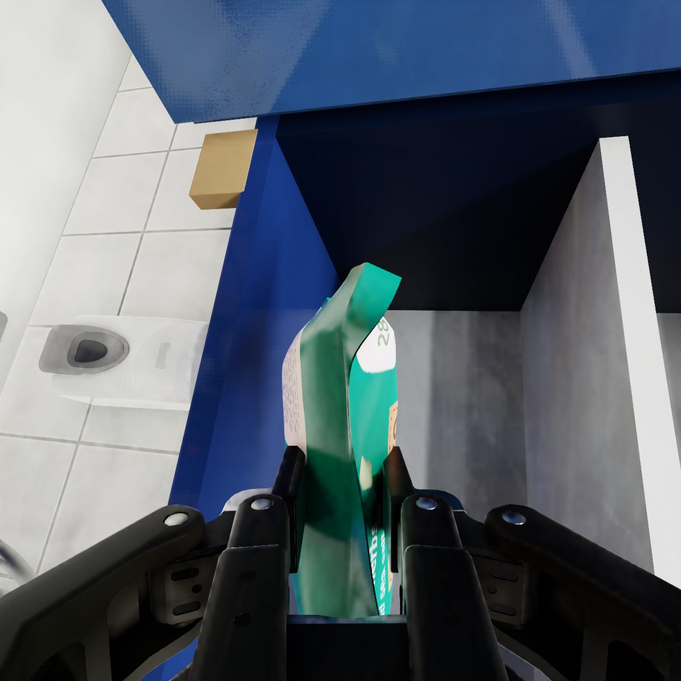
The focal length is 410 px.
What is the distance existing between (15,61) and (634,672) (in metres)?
1.10

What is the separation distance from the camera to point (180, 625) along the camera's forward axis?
88 millimetres

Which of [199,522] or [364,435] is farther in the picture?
[364,435]

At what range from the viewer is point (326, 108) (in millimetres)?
314

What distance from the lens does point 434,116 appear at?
29.4 centimetres

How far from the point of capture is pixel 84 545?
606 mm

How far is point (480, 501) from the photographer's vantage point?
49.6 centimetres

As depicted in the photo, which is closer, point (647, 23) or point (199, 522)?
point (199, 522)

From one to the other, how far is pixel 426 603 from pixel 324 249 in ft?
1.40

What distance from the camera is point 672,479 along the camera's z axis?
21.2 cm

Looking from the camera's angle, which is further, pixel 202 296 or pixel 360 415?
pixel 202 296

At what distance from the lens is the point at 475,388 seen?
1.783 feet

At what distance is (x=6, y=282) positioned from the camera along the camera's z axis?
74.7 centimetres

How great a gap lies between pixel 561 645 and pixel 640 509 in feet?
0.58

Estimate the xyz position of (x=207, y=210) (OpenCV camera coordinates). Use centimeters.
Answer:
(-25.4, -24.9, 78.2)

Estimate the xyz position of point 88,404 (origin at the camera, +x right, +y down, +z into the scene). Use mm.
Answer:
(-426, 108, 691)

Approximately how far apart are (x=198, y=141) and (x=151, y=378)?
1.794ft
